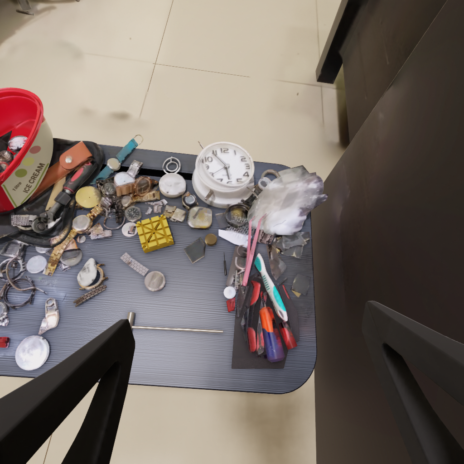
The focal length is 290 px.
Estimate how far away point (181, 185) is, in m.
0.523
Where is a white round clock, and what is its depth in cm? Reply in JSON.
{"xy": [219, 165], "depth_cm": 51.3}
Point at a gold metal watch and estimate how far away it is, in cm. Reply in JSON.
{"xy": [79, 226], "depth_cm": 47.8}
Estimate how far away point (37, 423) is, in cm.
6.2
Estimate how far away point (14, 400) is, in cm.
6.4
